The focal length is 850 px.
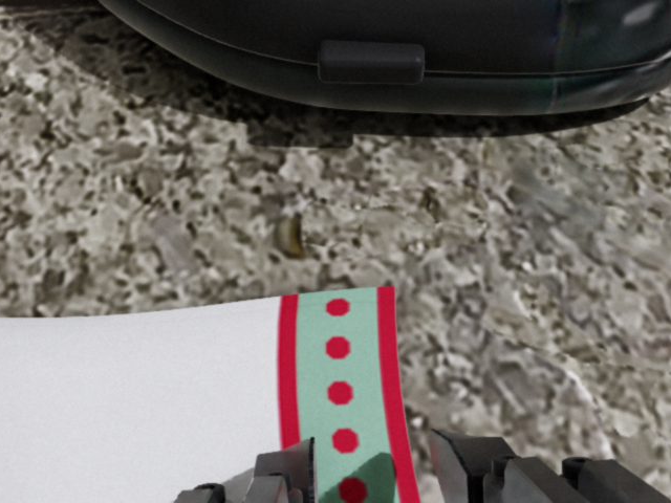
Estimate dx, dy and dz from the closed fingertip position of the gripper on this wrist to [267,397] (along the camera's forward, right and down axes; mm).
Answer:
(24, -30, -9)

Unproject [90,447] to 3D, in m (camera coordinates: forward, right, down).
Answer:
(0.243, -0.070, 0.056)

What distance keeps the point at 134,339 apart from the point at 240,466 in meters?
0.053

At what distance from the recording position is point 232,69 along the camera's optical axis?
0.307 m

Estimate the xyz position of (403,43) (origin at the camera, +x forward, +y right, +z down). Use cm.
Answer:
(27.8, 2.2, -6.8)

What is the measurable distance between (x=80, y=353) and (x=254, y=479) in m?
0.123

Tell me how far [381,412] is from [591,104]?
138 mm

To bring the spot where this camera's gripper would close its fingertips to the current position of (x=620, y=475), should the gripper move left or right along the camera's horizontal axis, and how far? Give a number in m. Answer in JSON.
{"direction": "right", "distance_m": 0.038}

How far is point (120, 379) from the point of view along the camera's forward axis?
256 mm

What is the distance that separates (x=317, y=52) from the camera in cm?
28.6

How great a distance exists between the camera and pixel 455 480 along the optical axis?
18.9cm

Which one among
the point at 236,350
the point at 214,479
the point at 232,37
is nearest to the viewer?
the point at 214,479

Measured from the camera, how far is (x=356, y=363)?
0.265 m

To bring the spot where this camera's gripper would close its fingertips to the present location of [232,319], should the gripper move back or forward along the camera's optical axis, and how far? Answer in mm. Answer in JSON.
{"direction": "forward", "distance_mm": 39}

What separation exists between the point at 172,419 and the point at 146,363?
0.021 meters

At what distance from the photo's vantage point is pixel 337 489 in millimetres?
242

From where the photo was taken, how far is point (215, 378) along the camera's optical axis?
0.848 ft

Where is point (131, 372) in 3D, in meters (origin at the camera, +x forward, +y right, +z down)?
(0.258, -0.062, 0.037)

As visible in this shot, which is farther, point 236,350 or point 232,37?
point 232,37

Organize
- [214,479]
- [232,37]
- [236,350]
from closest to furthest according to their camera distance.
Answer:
[214,479], [236,350], [232,37]

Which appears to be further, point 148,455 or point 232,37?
point 232,37

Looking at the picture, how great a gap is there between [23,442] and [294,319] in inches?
3.44

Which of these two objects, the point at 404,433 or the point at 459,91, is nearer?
the point at 404,433

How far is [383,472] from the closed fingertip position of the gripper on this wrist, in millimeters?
18

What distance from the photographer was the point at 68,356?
10.16 inches

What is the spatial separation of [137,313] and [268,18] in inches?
4.16

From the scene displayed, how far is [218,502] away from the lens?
0.159 meters
